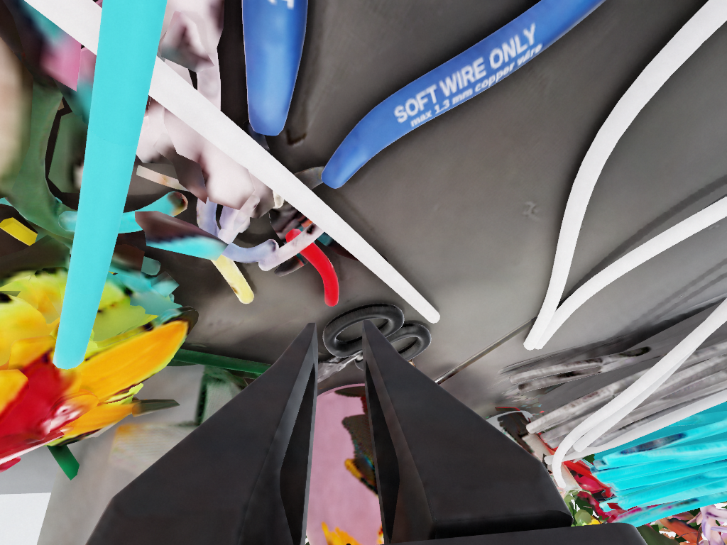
* **the point at (462, 69) depth value:** 79 mm
* **the curved white pipe cleaner near (715, 18) depth value:** 80 mm
* **the point at (17, 111) depth value:** 62 mm
* **the point at (83, 508) depth value:** 113 mm
* **the long turquoise pipe cleaner near (130, 64) depth value:** 39 mm
* **the blue handled cutting pliers near (420, 103) depth value:** 84 mm
* **the long white pipe cleaner near (178, 94) depth (from camera):** 61 mm
* **the point at (287, 270) camera depth:** 125 mm
